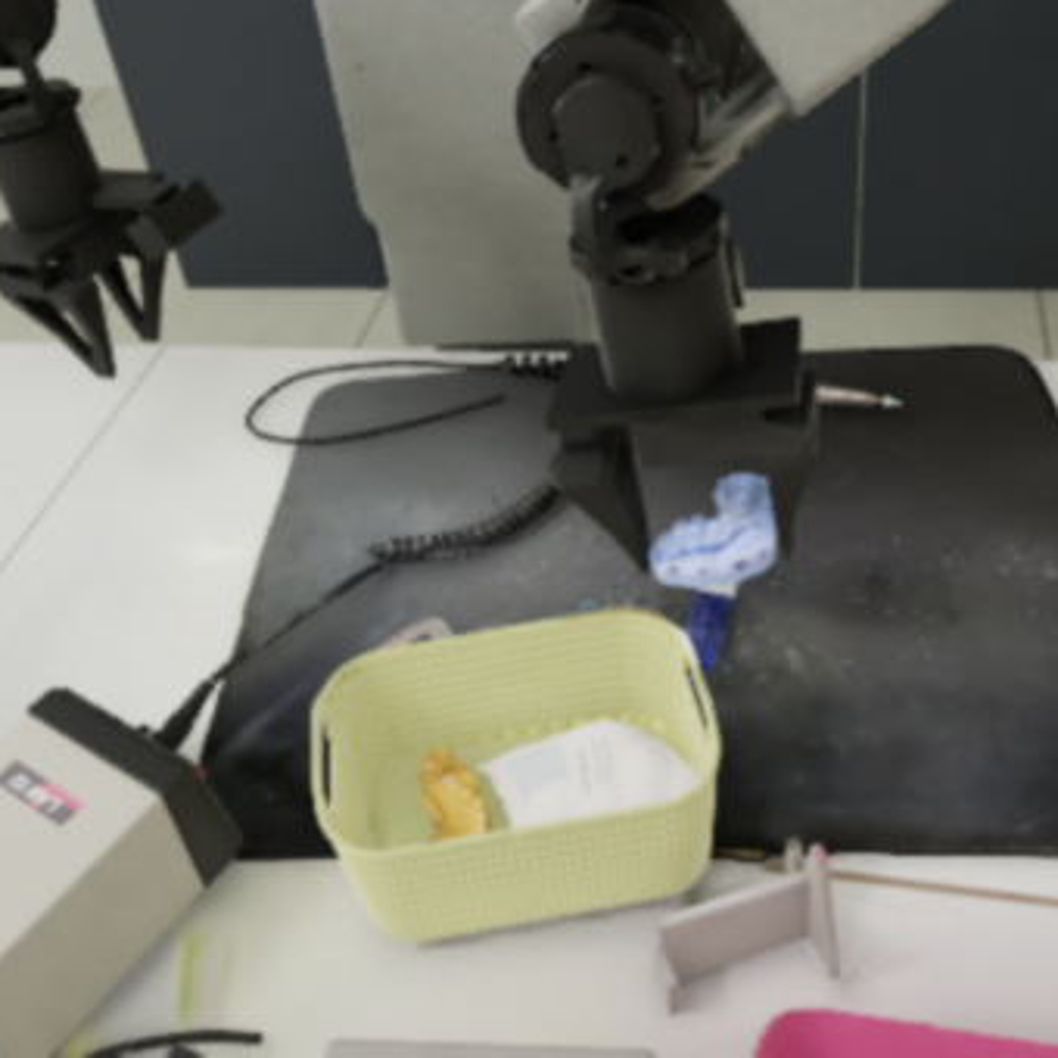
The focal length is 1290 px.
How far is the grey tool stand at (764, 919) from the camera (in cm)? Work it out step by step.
Actual span ≈ 7.3 cm
Edge pixels: (659, 944), (833, 904)
Apparent span = √((833 − 659)² + (944 − 904)²) = 179 px
Depth = focal length × actual span ÷ apparent span = 1290 × 7.3 ÷ 179 = 52.6 cm
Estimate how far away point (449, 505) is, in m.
0.83
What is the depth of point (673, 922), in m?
0.53
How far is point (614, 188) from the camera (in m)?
0.47
